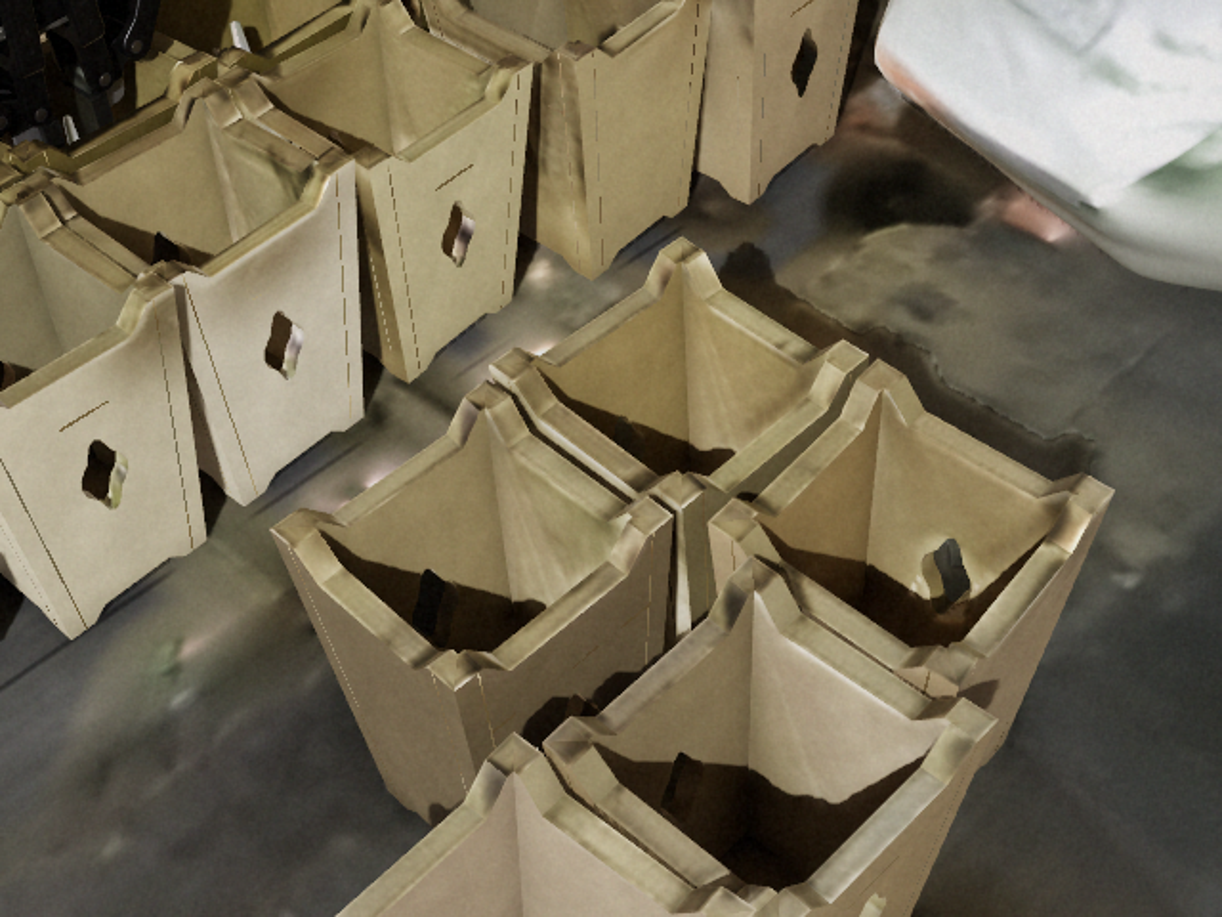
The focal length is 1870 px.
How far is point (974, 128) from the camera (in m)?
0.796
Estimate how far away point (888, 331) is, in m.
0.834
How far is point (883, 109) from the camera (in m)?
0.949
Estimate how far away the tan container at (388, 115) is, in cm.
82.1
